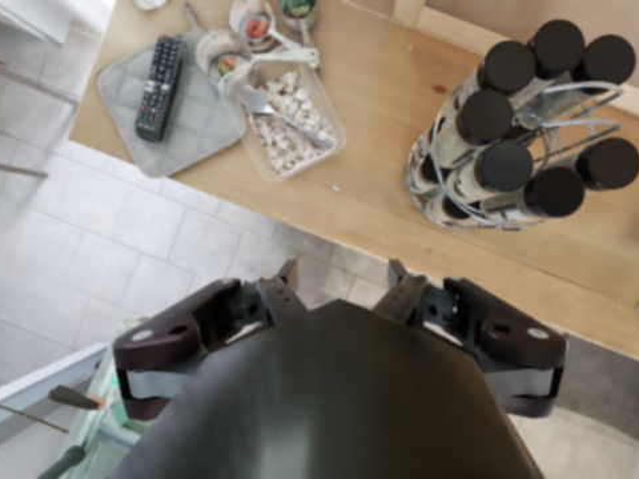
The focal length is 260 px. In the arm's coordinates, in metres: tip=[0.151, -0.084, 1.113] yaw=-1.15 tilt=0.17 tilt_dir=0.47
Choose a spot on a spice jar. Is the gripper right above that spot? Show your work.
Spice jar: pixel (462, 182)
Where the gripper would land: (347, 238)
Gap right in the image ≈ 0.117 m
Gap up in the image ≈ 0.079 m
Image right, in the arm's axes = (cos(yaw), sin(yaw)) = (cos(-1.15), sin(-1.15)) = (0.408, -0.913)
Image up, in the arm's axes = (-sin(yaw), cos(yaw)) = (0.913, 0.408)
Move = gap right × image right + gap up × image up = 0.117 × (0.408, -0.913) + 0.079 × (0.913, 0.408) = (0.120, -0.075) m
Target = tip + move = (0.151, -0.084) + (0.120, -0.075) = (0.271, -0.159) m
Length of the move = √(0.120² + (-0.075)²) = 0.142 m
Lined up (within 0.02 m)? 0.142 ≥ 0.02, so no
